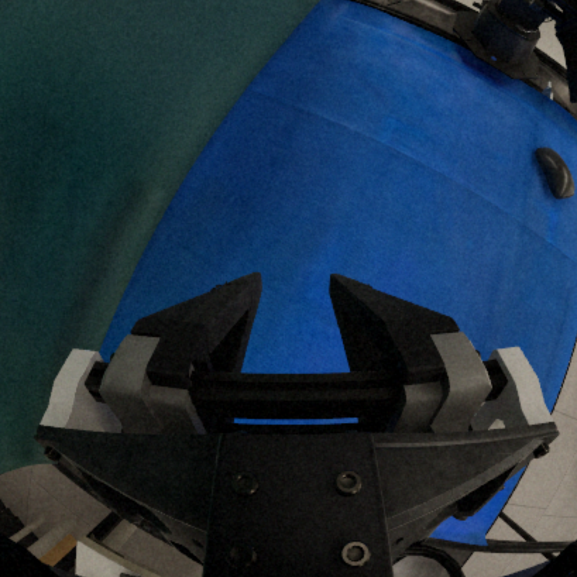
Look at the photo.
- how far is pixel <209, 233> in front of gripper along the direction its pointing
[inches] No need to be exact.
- 10 in
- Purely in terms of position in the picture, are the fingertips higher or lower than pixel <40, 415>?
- higher
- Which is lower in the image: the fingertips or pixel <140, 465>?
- pixel <140, 465>
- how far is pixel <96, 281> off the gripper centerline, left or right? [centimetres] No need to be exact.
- left: 26 cm
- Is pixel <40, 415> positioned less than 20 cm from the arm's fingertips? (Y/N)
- N
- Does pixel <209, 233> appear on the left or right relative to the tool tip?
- left
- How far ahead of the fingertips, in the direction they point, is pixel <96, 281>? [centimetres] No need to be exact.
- 16 cm
